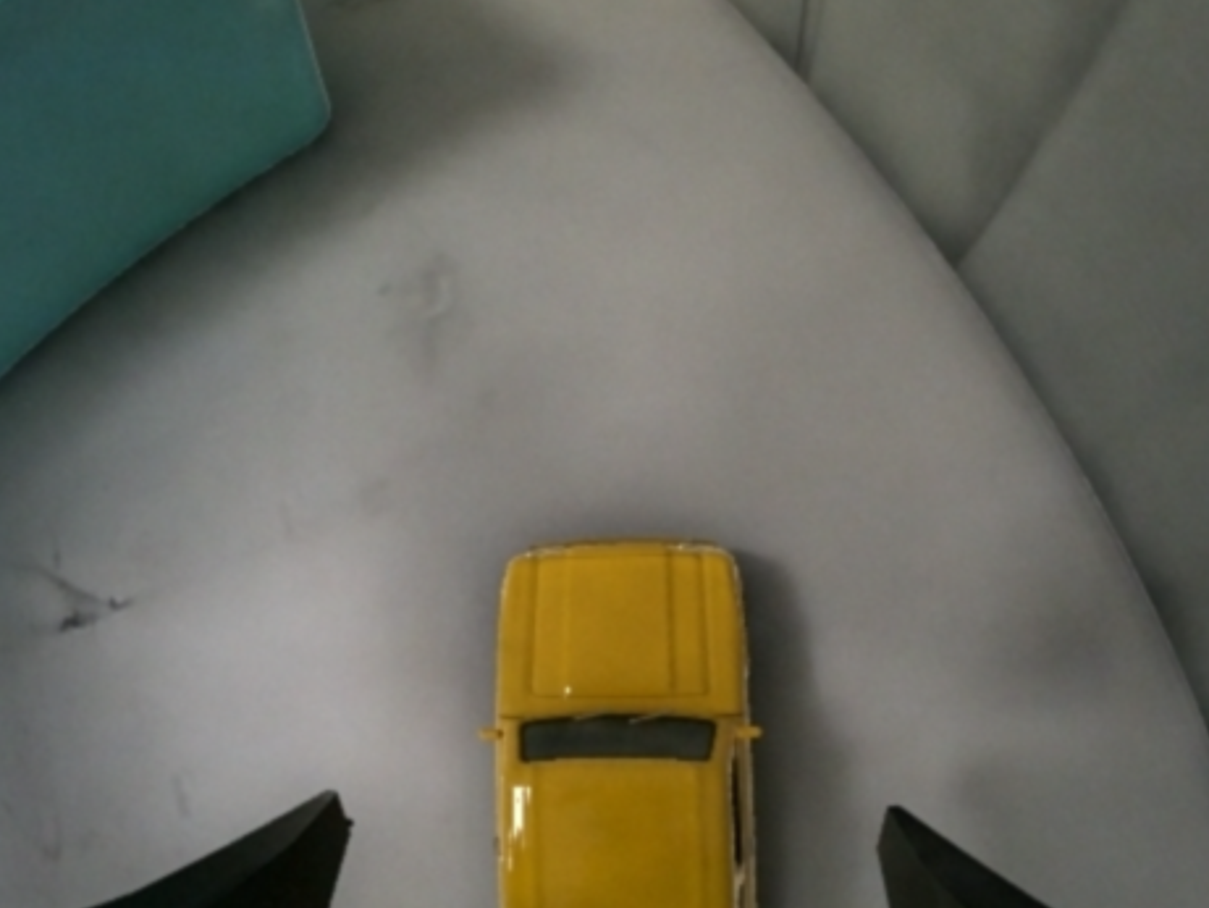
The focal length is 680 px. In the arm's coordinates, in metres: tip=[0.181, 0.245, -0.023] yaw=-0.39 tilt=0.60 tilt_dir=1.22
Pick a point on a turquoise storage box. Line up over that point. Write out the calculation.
Turquoise storage box: pixel (35, 140)
Where the gripper would land: (622, 811)
Offset right in the picture: about -0.161 m
Offset up in the picture: about 0.134 m
Picture right, in the arm's axes = (cos(yaw), sin(yaw)) = (cos(-0.39), sin(-0.39)) = (0.925, -0.380)
Picture up, in the arm's axes = (-sin(yaw), cos(yaw)) = (0.380, 0.925)
Move = offset right * picture right + offset up * picture up = -0.161 * (0.925, -0.380) + 0.134 * (0.380, 0.925) = (-0.098, 0.185) m
New position = tip + move = (0.181, 0.245) + (-0.098, 0.185) = (0.083, 0.430) m
Distance to move = sqrt((-0.098)^2 + 0.185^2) = 0.209 m
Lined up before the move (within 0.02 m)? 0.209 >= 0.02, so no
